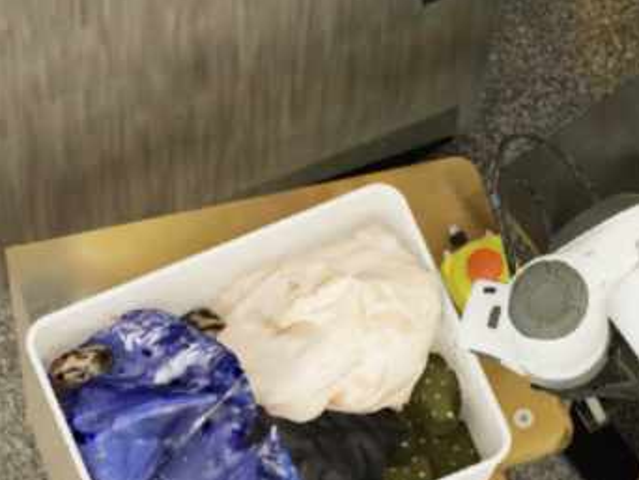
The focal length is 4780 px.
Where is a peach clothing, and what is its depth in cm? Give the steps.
Position in the image: (387, 305)
Endpoints: (304, 250), (365, 412)
Apparent span = sqrt((365 - 304)**2 + (412 - 250)**2) = 173 px
Actual span ~ 16.9 cm
Depth = focal length * actual span / apparent span = 4780 * 16.9 / 173 = 466.9 cm
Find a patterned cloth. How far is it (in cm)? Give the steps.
Position in the image: (75, 374)
Endpoints: (54, 383), (108, 348)
Apparent span = sqrt((108 - 54)**2 + (383 - 348)**2) = 64 px
Actual span ~ 6.0 cm
Depth = focal length * actual span / apparent span = 4780 * 6.0 / 64 = 448.1 cm
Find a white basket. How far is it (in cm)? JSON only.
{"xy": [344, 211], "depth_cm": 447.7}
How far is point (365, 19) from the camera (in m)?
4.837
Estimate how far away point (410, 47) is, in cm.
497.9
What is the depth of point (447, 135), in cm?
533.6
